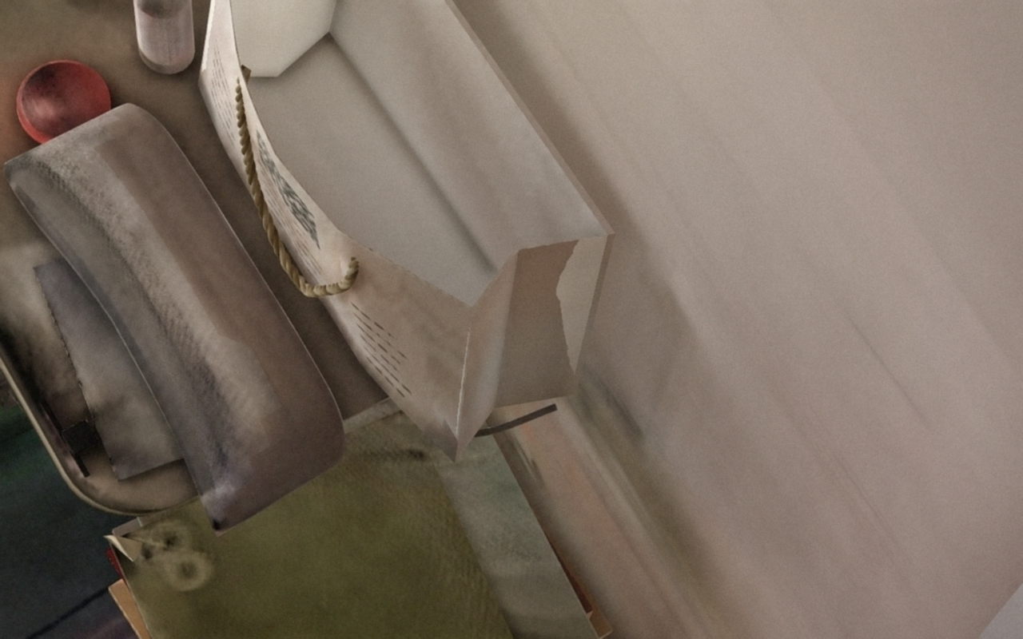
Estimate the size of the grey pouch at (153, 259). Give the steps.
Actual size: about 23.7 cm
Edges: (76, 127), (291, 493)
Apparent size = sqrt((291 - 76)^2 + (493 - 127)^2) = 424 px
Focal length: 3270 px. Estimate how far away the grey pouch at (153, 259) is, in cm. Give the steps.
Depth = focal length * actual size / apparent size = 3270 * 23.7 / 424 = 182.8 cm
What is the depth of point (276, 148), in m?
1.81
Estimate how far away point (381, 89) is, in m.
1.81
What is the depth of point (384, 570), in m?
1.88
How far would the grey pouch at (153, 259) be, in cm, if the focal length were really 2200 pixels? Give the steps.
Depth = focal length * actual size / apparent size = 2200 * 23.7 / 424 = 123.0 cm
